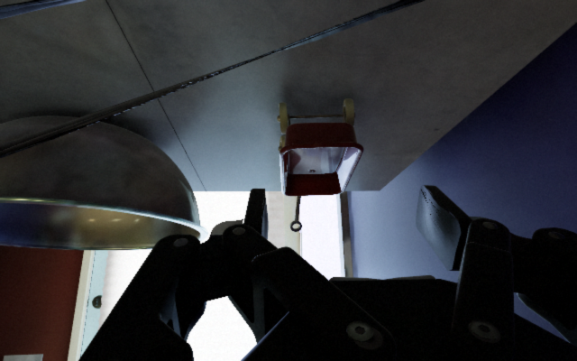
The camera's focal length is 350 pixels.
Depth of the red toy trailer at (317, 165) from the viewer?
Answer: Estimated at 278 mm.
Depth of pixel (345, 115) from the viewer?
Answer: Estimated at 229 mm.
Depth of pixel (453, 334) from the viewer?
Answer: Estimated at 72 mm.
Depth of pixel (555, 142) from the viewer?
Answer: Estimated at 210 mm.
